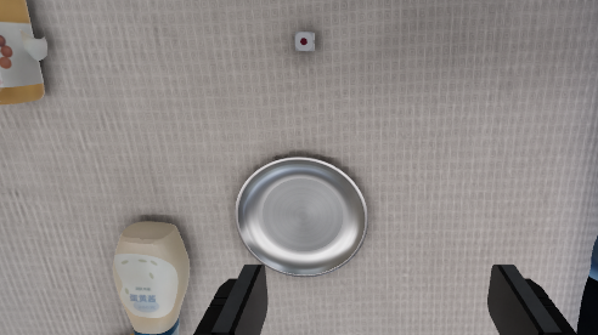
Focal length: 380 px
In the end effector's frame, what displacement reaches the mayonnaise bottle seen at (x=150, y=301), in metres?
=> 0.221 left, then 0.168 down, then 0.198 forward
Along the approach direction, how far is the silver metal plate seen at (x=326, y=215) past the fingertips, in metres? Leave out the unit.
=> 0.240
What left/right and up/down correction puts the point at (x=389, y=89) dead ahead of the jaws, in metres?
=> 0.024 right, then 0.043 up
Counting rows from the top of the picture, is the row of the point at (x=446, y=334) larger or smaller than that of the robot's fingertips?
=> larger
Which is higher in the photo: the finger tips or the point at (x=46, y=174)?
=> the point at (x=46, y=174)
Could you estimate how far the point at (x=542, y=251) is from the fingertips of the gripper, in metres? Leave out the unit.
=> 0.340
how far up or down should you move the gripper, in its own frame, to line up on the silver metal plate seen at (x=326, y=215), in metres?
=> 0.091 down
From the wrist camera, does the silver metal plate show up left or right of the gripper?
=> left
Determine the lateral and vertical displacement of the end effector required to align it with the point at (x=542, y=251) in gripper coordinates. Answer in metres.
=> 0.200 right, then 0.135 down
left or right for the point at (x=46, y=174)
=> left
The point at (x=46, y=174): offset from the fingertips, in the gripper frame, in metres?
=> 0.332 left, then 0.045 down, then 0.246 forward
